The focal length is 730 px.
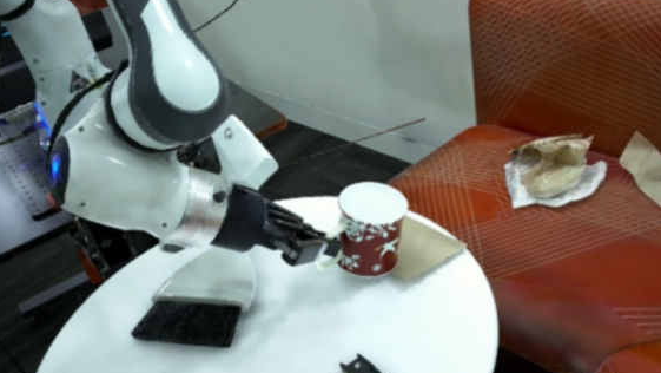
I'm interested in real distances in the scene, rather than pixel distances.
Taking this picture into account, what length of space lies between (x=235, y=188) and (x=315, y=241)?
0.119m

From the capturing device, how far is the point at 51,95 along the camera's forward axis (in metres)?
1.262

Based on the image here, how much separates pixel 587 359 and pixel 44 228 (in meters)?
0.909

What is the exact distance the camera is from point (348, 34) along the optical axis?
2427 mm

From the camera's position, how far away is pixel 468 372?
0.816m

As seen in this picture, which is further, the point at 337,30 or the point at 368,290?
the point at 337,30

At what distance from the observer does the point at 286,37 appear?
2.682 m

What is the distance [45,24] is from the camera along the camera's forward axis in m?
1.194

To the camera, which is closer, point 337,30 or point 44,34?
point 44,34

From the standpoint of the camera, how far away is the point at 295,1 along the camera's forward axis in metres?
2.539

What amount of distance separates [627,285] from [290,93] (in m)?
1.836

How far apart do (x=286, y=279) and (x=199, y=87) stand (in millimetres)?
378

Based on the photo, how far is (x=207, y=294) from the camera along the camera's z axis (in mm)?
985

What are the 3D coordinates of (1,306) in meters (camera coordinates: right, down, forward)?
(-1.017, 0.372, 2.309)

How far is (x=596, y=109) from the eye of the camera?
1565 mm

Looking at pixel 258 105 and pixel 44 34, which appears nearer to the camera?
pixel 44 34

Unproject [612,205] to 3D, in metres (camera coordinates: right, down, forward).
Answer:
(0.562, 0.038, 1.422)

